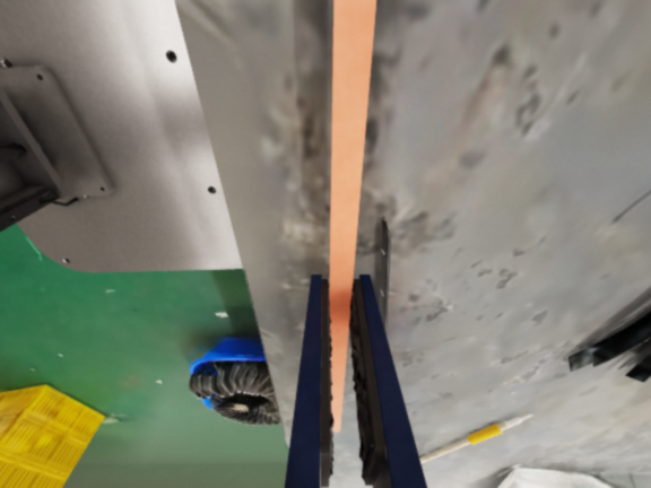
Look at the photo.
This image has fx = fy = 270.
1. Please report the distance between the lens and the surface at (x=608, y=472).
About 255 mm
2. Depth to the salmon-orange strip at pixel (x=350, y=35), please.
About 53 mm
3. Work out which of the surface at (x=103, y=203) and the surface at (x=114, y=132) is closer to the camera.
The surface at (x=114, y=132)
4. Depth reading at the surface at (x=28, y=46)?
About 326 mm
